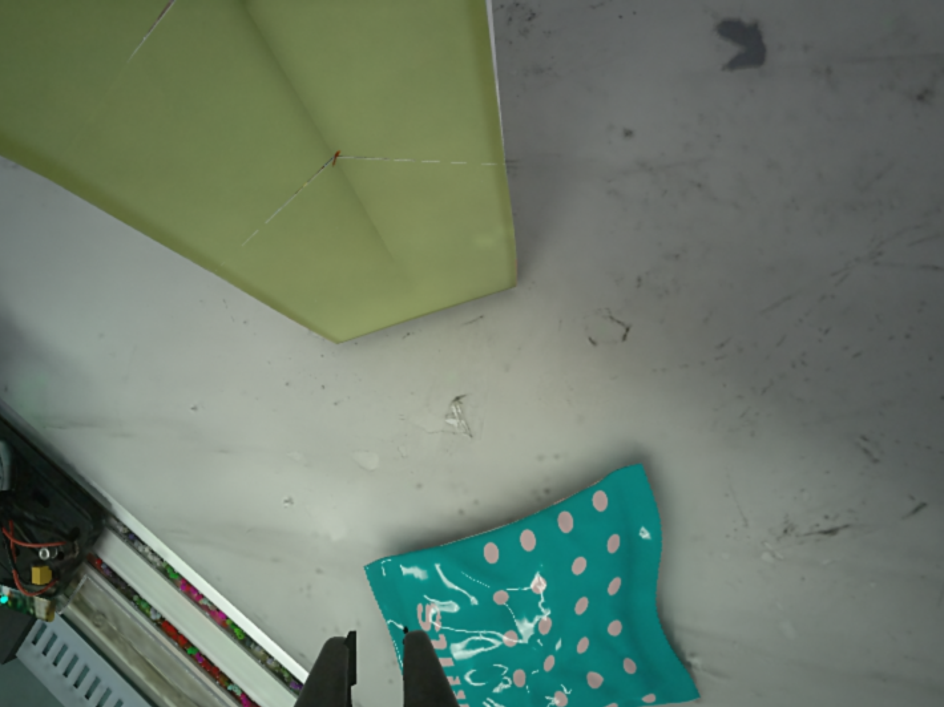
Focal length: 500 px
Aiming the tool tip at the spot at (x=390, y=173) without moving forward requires 0.6 cm to the right and 7.9 cm up.
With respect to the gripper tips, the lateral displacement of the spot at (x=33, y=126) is 6.0 cm to the left.
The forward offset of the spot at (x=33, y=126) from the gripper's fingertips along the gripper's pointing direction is 4.2 cm.
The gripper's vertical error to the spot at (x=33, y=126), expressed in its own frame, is 9.0 cm up.
